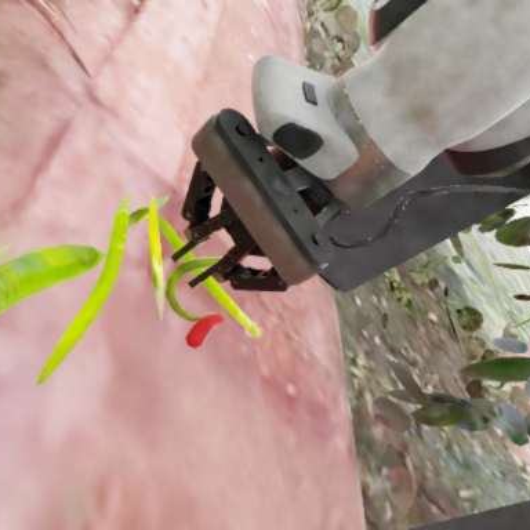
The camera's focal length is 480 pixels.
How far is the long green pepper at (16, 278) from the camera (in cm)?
32.8
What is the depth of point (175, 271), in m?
0.466
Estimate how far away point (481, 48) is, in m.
0.268
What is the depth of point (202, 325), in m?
0.452
